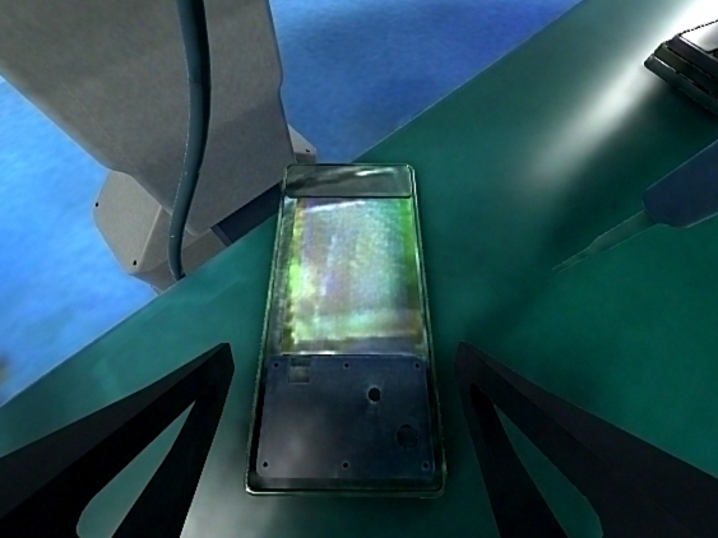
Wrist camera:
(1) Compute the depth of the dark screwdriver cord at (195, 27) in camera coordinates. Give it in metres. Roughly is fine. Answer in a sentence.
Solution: The dark screwdriver cord at (195, 27) is at a depth of 0.06 m.
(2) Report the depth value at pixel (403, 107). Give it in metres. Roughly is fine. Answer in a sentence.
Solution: From where the picture was taken, pixel (403, 107) is about 1.25 m away.
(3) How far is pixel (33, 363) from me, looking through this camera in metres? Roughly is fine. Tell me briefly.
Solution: The picture puts pixel (33, 363) at a depth of 0.80 m.
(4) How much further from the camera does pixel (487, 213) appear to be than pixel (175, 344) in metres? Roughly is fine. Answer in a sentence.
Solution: Relative to the camera, pixel (487, 213) is deeper than pixel (175, 344) by 0.04 m.
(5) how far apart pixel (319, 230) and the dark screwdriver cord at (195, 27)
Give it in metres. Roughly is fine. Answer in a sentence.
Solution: The straight-line distance between pixel (319, 230) and the dark screwdriver cord at (195, 27) is 0.10 m.
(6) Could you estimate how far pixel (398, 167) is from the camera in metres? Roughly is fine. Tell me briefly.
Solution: The camera is separated from pixel (398, 167) by 0.17 m.
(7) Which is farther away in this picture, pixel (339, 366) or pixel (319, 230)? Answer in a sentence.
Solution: Between pixel (339, 366) and pixel (319, 230), the one lying at greater depth is pixel (319, 230).
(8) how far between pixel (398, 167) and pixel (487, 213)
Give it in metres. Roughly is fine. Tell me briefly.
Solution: The 3D distance between pixel (398, 167) and pixel (487, 213) comes to 0.06 m.
